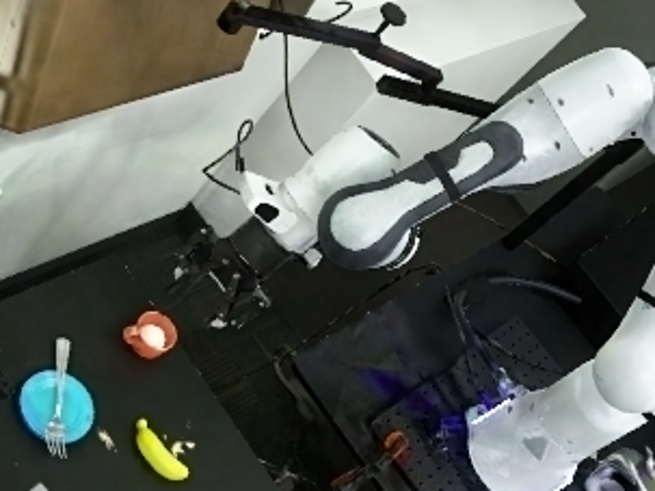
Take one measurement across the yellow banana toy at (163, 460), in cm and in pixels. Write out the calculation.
Actual size ~ 8.2 cm
Opposite edges: (138, 433), (181, 479)
Size in pixels = sqrt((181 - 138)**2 + (479 - 433)**2) = 63 px
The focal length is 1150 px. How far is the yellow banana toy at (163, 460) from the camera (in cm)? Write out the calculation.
Distance from the camera = focal length * actual size / size in pixels = 1150 * 8.2 / 63 = 149.7 cm
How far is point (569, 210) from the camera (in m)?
2.294
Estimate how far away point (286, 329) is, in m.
2.790
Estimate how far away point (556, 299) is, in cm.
211.0
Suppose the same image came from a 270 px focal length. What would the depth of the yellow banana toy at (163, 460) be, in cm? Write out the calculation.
Distance from the camera = focal length * actual size / size in pixels = 270 * 8.2 / 63 = 35.1 cm
